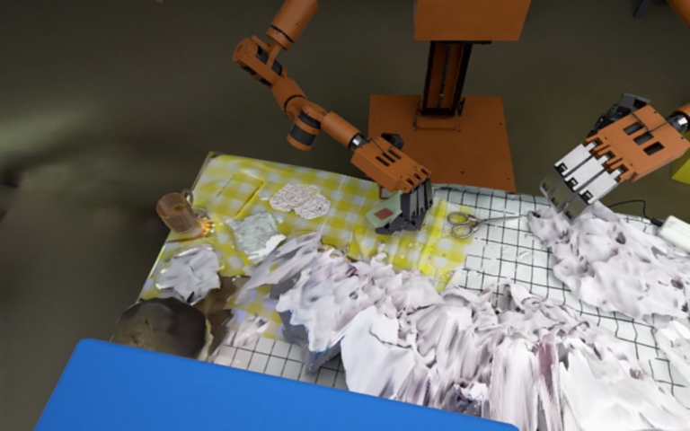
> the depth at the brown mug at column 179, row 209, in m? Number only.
1.21
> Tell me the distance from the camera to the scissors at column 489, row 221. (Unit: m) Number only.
1.19
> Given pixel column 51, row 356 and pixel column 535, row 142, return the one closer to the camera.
pixel column 51, row 356
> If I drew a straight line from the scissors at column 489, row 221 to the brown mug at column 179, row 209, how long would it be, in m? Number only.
0.82
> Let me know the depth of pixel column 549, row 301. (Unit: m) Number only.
1.05
